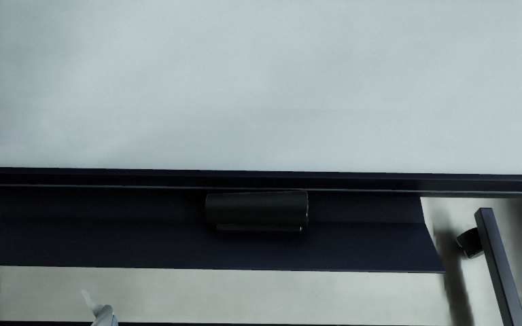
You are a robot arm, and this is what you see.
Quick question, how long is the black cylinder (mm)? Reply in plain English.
I'd say 37mm.
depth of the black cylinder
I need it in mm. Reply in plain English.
The camera is 154mm from the black cylinder.
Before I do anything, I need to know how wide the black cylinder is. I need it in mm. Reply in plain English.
Just about 15mm.
